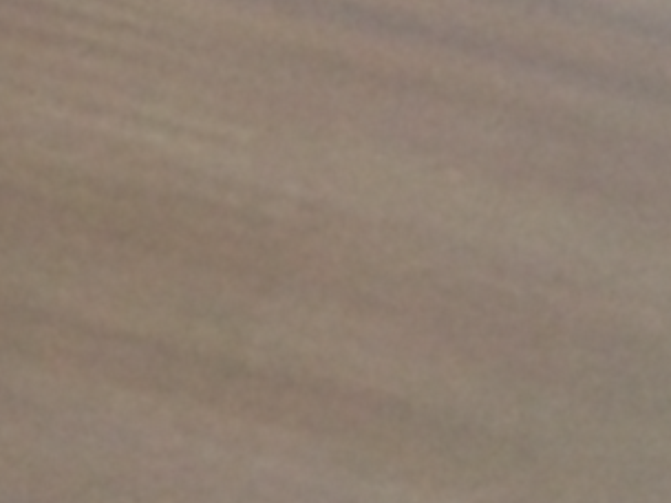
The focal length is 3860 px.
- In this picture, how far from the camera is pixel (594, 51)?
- Roughly 0.478 m.
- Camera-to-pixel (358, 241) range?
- Roughly 0.453 m.
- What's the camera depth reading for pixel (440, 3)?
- Roughly 0.479 m.
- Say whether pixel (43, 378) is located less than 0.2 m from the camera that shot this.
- No.
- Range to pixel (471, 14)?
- Roughly 0.479 m.
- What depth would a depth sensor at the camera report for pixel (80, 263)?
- Roughly 0.446 m.
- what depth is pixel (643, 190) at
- Roughly 0.465 m.
